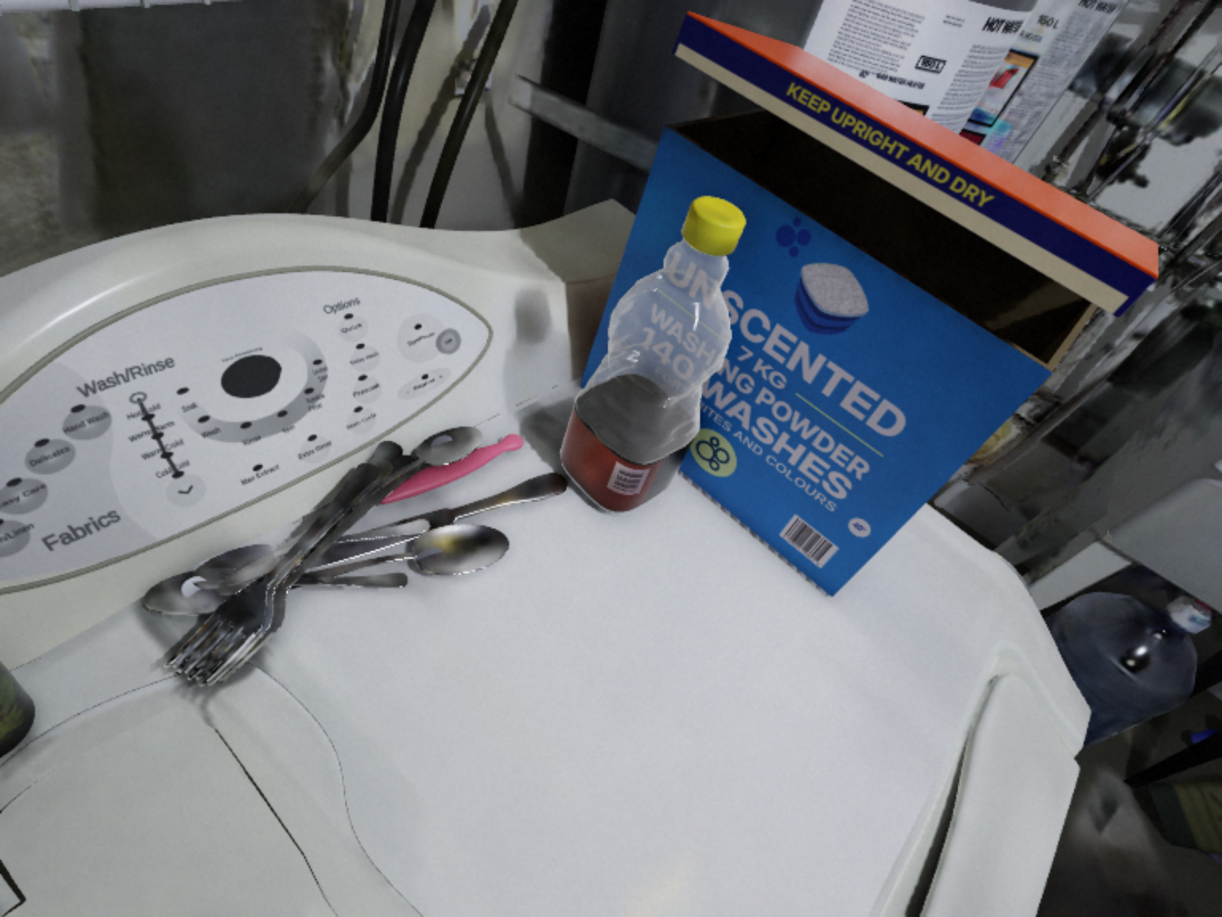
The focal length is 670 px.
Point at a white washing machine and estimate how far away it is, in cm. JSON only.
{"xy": [995, 860], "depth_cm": 47.7}
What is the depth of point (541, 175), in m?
1.089
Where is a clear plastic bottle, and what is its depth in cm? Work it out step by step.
Position in the image: (634, 432)
Edge pixels: (607, 330), (710, 374)
Size in pixels = √((710 − 607)² + (374 − 330)²) = 112 px
Physical size ≈ 7.5 cm
Distance from the camera = focal length × physical size / size in pixels = 670 × 7.5 / 112 = 44.9 cm
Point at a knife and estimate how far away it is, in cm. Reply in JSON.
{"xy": [517, 494], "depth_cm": 51.2}
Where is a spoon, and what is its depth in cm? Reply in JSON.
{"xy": [478, 542], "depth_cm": 47.7}
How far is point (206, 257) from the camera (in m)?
0.376
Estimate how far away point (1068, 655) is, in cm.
141.7
